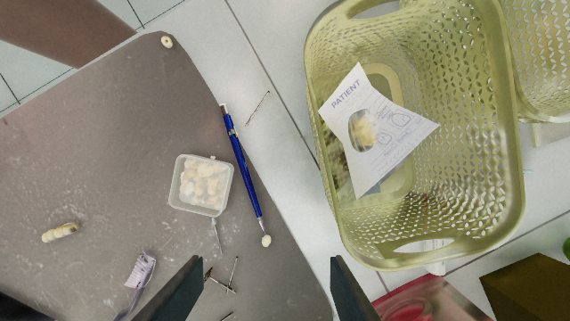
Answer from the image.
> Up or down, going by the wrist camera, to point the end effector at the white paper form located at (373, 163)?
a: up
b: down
a
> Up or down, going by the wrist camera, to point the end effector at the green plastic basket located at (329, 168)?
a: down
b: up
b
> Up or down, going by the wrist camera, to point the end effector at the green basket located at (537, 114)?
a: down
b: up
b
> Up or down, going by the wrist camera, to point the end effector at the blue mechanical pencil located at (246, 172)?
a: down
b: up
b
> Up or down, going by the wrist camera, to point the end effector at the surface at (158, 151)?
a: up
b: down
a
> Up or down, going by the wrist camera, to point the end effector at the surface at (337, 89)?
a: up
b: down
a
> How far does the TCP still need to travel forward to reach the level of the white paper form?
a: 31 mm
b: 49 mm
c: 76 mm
c
